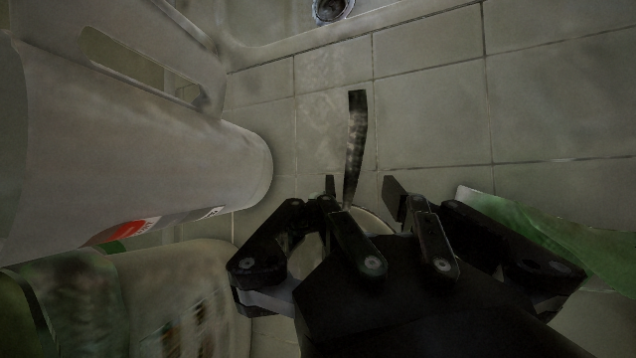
Input: gripper-frame offset to point [258, 207]? No need to be exact. Reply in plain English.
Output: You'd move 5 inches to the left, 3 inches down and 4 inches forward.
Input: gripper-frame offset to point [138, 248]? No need to be exact. Reply in plain English.
Output: You'd move 13 inches to the left, 6 inches down and 3 inches forward.
Input: how far forward must the claw go to be level with point [349, 64]
No need to be exact. Reply in plain English.
Output: 5 inches from the fingertips.
